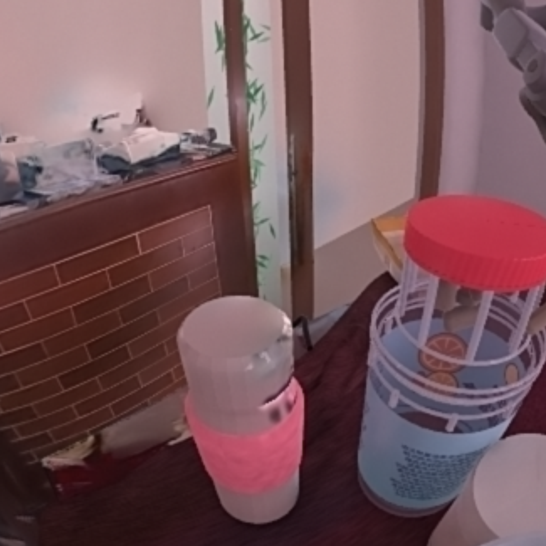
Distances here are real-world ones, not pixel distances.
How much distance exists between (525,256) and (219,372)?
5.64 inches

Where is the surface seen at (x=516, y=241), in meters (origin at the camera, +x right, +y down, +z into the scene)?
(0.111, -0.011, 0.147)

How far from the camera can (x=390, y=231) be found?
648mm

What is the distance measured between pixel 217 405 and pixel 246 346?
1.44 inches

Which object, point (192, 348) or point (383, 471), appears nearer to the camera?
point (192, 348)

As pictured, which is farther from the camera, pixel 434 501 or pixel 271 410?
pixel 434 501

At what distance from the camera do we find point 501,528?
0.139 meters

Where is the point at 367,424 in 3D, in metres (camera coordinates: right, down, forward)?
(0.062, 0.104, 0.237)

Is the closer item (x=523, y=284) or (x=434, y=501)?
(x=523, y=284)

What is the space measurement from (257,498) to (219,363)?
13.0 cm

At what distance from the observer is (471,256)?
0.141 meters

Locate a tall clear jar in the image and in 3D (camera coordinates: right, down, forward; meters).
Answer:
(454, 321), at (0.084, 0.025, 0.161)

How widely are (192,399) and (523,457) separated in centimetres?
19.7

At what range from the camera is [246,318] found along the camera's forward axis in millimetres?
195

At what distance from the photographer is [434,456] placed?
0.191 m

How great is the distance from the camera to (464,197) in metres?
0.200

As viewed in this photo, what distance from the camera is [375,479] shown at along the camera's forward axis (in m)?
0.242

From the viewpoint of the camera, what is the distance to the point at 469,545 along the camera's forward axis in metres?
0.157
